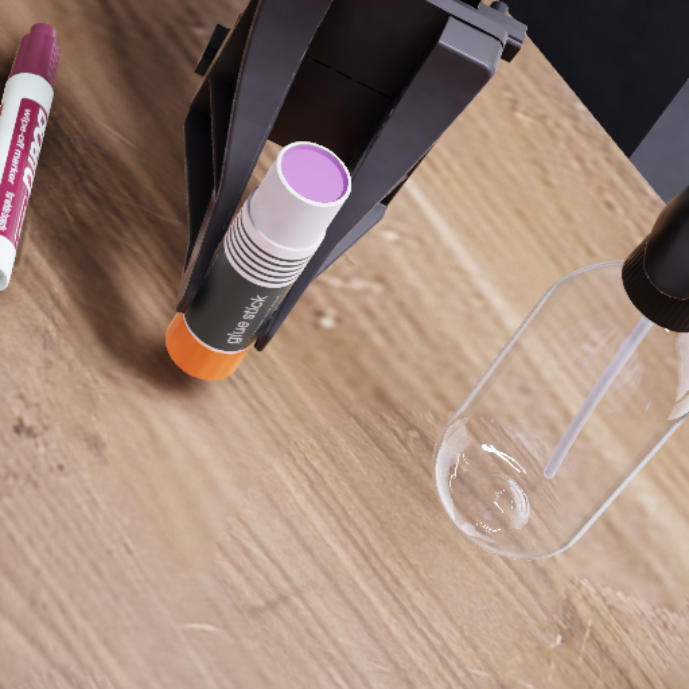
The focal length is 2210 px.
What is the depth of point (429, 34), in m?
0.695
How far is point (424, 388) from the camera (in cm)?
79.8
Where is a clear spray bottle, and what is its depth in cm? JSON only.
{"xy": [548, 397], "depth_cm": 69.7}
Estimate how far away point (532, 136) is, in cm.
90.4
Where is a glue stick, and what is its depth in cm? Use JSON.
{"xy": [272, 244], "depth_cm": 68.1}
